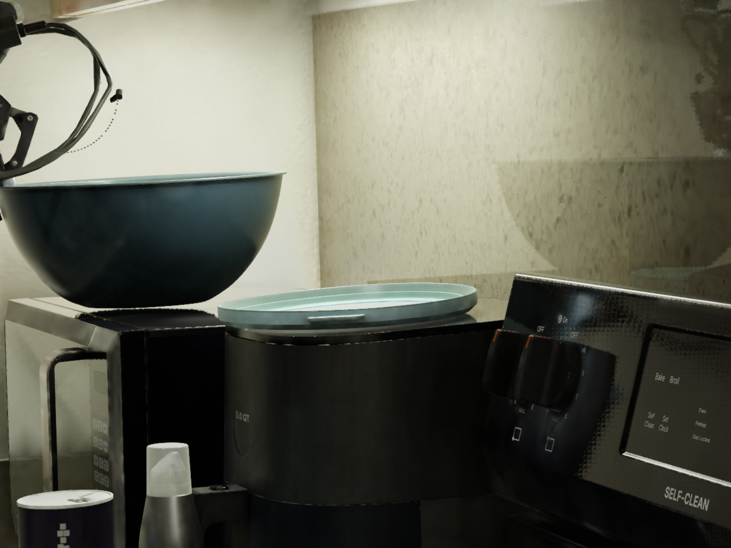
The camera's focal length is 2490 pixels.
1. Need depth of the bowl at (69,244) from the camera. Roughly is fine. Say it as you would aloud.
Two hundred thirty-nine centimetres.
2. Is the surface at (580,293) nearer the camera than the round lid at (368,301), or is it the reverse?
The surface at (580,293).
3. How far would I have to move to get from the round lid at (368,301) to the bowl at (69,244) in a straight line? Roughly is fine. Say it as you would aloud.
Thirty-four centimetres.
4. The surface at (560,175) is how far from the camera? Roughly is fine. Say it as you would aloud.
Two hundred sixteen centimetres.
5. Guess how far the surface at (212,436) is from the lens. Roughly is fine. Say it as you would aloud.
Two hundred twenty-nine centimetres.
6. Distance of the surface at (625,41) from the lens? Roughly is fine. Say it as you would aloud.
Two hundred two centimetres.
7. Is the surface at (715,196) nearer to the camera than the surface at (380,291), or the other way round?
The surface at (715,196).
